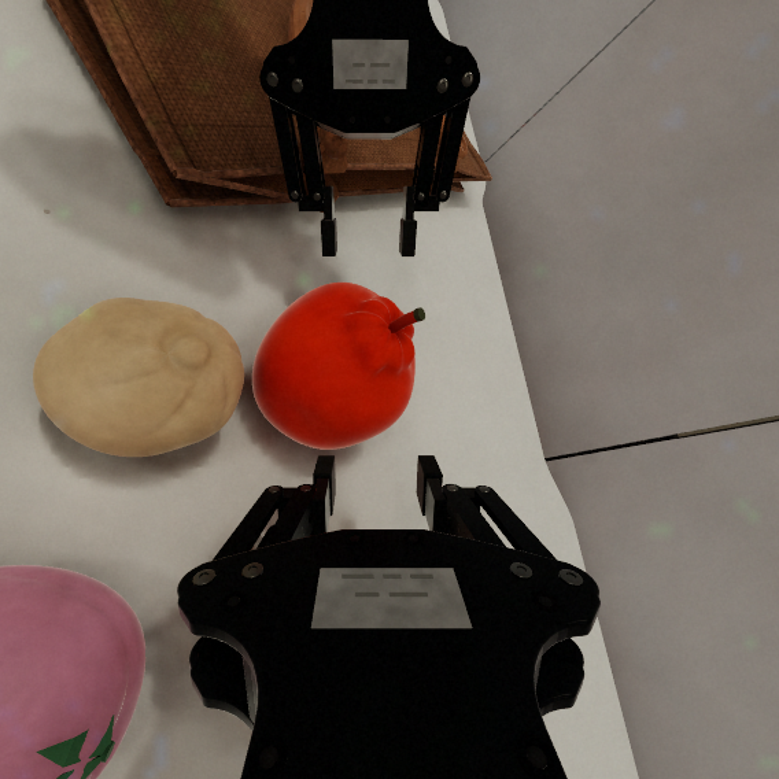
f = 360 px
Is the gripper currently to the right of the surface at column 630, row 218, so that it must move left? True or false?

false

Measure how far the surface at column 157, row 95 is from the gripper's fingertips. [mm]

211 mm

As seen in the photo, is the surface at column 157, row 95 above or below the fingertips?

above

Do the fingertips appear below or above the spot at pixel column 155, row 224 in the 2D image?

below

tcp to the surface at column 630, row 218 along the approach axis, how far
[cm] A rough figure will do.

23 cm

